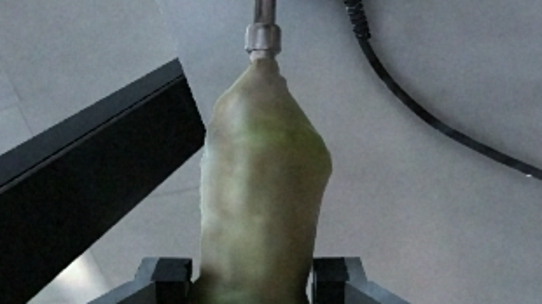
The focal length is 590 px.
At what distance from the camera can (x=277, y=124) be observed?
6.66 inches

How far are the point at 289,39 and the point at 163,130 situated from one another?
104mm

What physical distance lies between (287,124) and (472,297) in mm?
262

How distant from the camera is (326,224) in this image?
394mm

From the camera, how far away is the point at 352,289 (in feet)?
0.531

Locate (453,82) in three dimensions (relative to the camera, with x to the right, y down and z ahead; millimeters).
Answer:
(101, -38, 326)

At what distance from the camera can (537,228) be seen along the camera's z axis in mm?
344

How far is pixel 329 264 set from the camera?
174 mm

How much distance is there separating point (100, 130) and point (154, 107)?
56mm

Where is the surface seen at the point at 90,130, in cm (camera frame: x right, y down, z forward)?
(-10.5, -1.2, 33.9)

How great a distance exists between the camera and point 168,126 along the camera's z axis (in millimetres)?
393

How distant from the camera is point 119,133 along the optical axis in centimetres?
34.8

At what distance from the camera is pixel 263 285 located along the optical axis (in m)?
0.166

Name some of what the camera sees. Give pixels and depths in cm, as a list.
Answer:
- pale lumpy handle [261, 243]: 16.6 cm
